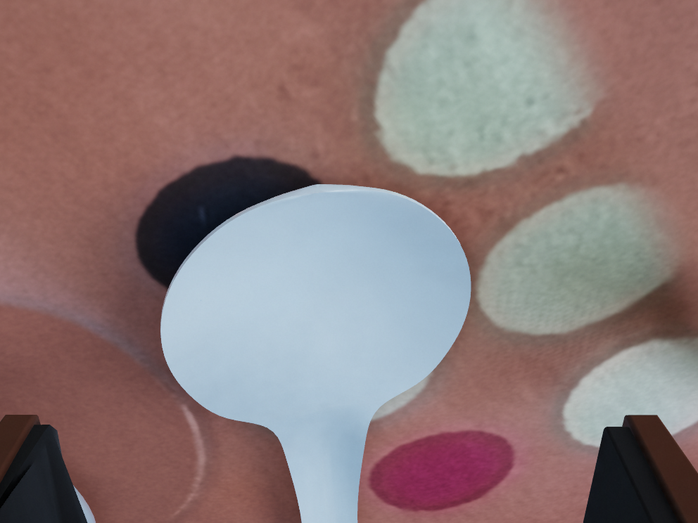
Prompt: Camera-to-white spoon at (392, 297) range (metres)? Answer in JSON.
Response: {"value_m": 0.135}

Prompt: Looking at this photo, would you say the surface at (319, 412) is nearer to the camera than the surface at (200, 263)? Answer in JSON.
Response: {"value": false}

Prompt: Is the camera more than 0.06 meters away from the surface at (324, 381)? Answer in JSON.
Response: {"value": true}

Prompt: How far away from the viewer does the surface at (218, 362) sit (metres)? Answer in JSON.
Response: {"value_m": 0.133}

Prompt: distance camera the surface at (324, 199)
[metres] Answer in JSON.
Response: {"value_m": 0.106}

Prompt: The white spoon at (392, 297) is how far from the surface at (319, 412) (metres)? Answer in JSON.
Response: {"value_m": 0.032}

